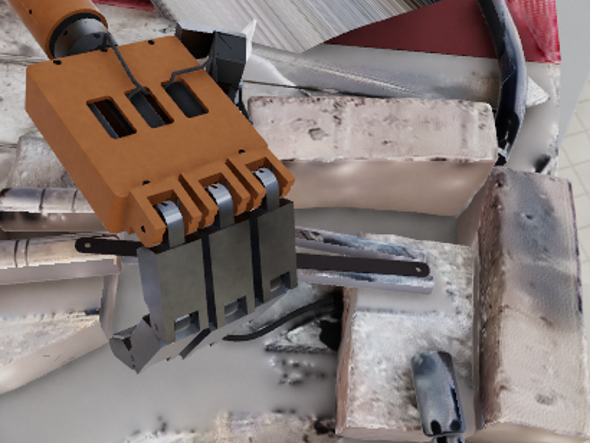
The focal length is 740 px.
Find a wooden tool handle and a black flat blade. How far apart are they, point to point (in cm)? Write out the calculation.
Wooden tool handle: at (41, 259), depth ≈ 60.5 cm
Black flat blade: at (354, 263), depth ≈ 63.0 cm
Gap across the image ≈ 26.0 cm
Depth gap = 63.0 - 60.5 = 2.5 cm
Straight-line distance = √(gap across the image² + depth gap²) = √(26.0² + 2.5²) = 26.1 cm
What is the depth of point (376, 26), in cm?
82.5
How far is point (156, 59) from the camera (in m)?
0.52
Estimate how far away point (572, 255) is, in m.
0.61
